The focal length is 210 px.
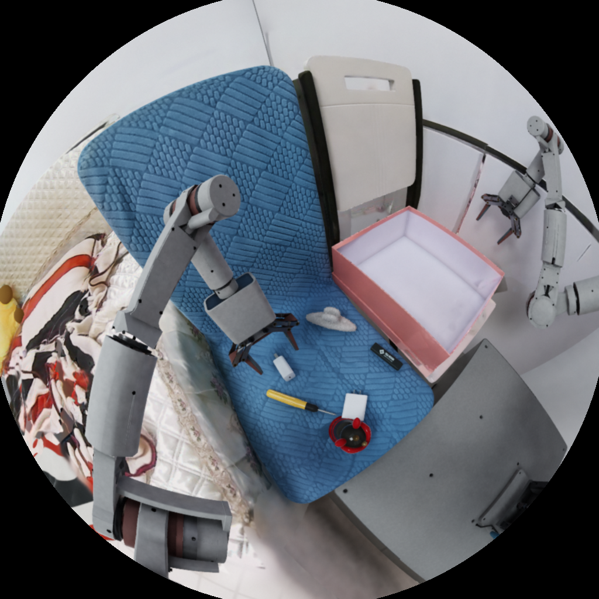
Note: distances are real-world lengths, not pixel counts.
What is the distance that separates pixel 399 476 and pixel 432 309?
40.6 centimetres

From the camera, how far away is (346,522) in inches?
16.55

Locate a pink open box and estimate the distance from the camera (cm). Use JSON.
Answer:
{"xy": [424, 271], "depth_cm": 53.2}

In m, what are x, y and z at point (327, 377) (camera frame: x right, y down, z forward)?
(0.059, 0.165, 0.426)

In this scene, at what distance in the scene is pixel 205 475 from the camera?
221 millimetres

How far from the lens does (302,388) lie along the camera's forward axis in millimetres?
424

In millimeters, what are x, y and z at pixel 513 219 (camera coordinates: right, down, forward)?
(512, -191, 296)

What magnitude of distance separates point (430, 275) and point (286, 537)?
690 mm

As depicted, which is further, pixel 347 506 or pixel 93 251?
pixel 93 251

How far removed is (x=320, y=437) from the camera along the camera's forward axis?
356mm

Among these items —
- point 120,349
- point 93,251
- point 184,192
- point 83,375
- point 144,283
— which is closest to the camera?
point 120,349

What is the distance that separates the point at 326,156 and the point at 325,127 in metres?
0.058

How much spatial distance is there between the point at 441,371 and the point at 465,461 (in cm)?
24.7

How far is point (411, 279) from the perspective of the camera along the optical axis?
0.524 meters

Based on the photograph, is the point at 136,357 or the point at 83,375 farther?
the point at 83,375

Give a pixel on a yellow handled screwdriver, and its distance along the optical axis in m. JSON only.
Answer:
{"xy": [271, 392], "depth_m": 0.413}

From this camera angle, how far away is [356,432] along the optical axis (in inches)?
11.51

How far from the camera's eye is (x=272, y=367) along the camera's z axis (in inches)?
18.01

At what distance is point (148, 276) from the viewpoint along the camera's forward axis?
0.485 feet
